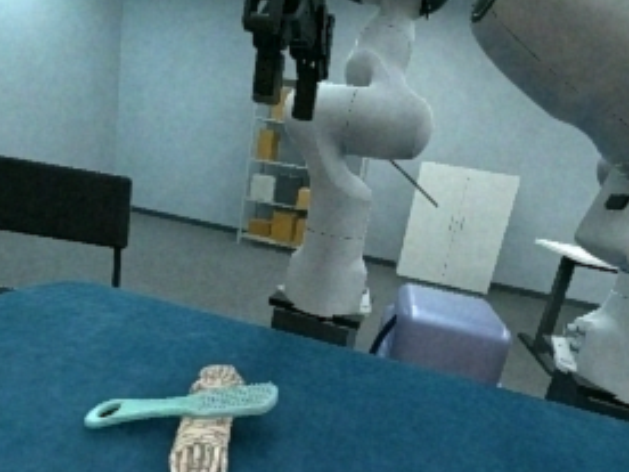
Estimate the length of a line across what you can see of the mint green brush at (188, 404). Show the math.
True size ≈ 17.2 cm
Edges: (89, 414), (277, 397)
Size in the image = sqrt((277 - 89)^2 + (414 - 397)^2) = 189 px
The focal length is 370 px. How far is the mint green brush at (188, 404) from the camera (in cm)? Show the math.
Distance from the camera = focal length * true size / size in the image = 370 * 17.2 / 189 = 33.7 cm
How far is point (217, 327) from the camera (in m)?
0.557
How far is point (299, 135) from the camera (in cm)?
63.0
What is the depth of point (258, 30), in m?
0.266
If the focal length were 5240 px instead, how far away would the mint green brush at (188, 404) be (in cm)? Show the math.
Distance from the camera = focal length * true size / size in the image = 5240 * 17.2 / 189 = 476.9 cm
